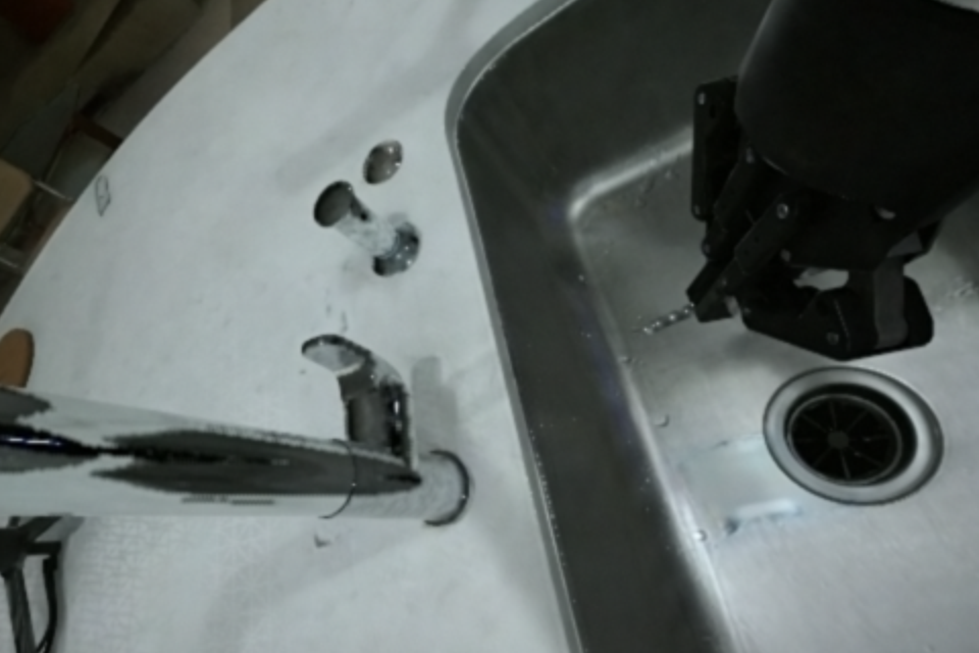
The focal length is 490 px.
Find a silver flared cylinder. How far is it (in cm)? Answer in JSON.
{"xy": [347, 209], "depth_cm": 35.4}
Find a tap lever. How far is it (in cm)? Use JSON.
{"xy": [355, 362], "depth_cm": 28.8}
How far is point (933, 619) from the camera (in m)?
0.37
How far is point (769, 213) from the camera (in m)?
0.17
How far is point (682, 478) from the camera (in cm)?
47.4
